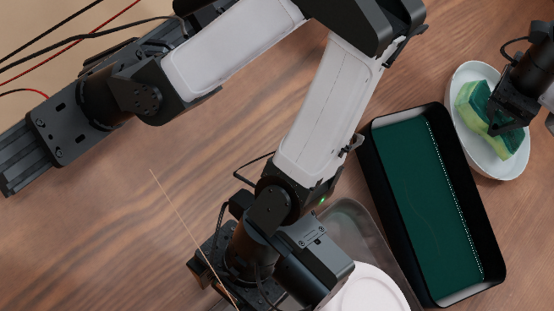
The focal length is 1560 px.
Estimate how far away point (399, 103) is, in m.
2.179
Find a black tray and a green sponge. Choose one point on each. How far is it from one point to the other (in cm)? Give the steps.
Black tray: at (424, 209), depth ≈ 212.8 cm
Green sponge: at (467, 101), depth ≈ 223.3 cm
Gap across the image ≈ 16.9 cm
Depth gap = 223.3 - 212.8 = 10.5 cm
Total distance = √(gap across the image² + depth gap²) = √(16.9² + 10.5²) = 19.9 cm
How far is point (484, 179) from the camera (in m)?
2.266
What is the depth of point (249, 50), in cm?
154.0
